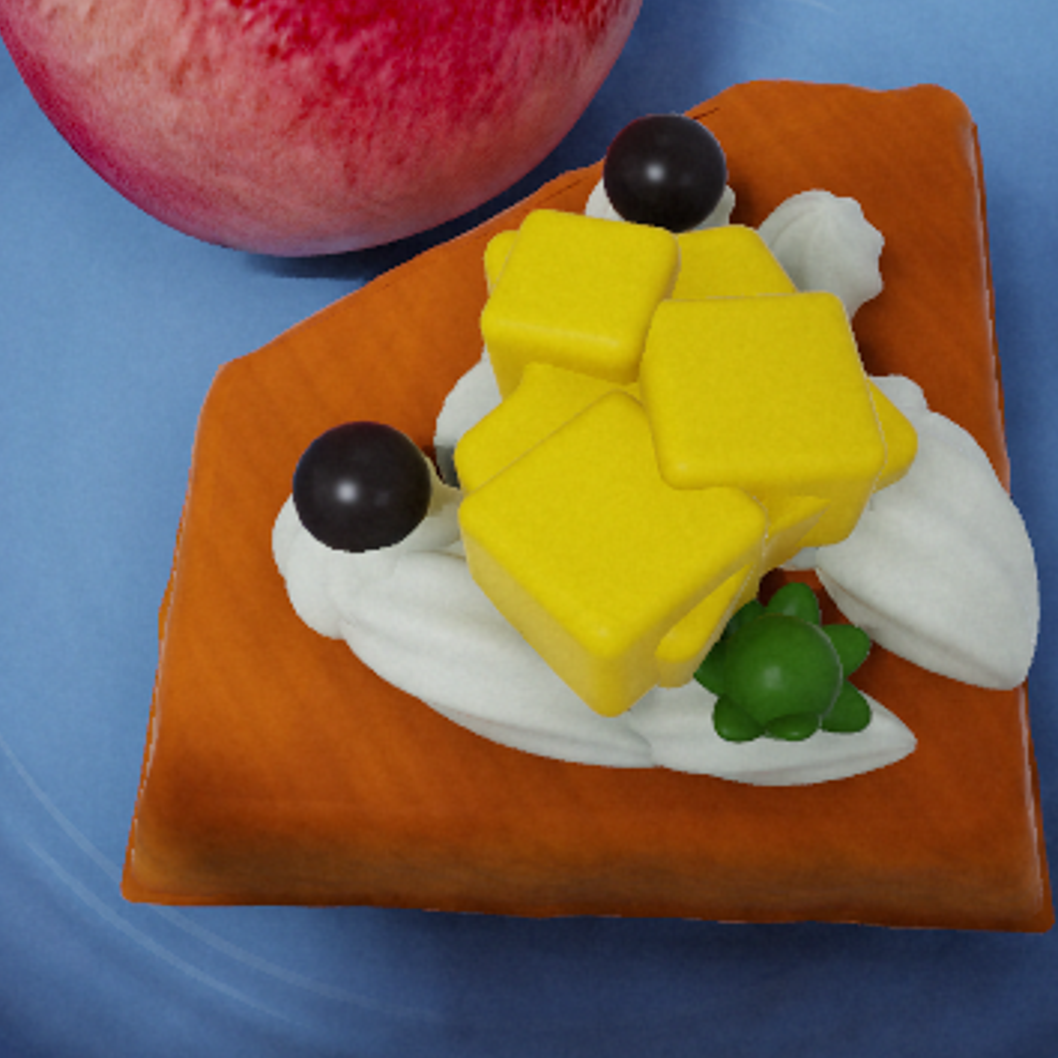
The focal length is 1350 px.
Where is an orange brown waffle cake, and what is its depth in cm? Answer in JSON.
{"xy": [494, 670], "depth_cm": 10.8}
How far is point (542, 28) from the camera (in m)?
0.132
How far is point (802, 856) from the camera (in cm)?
11.3
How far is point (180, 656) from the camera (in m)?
0.118
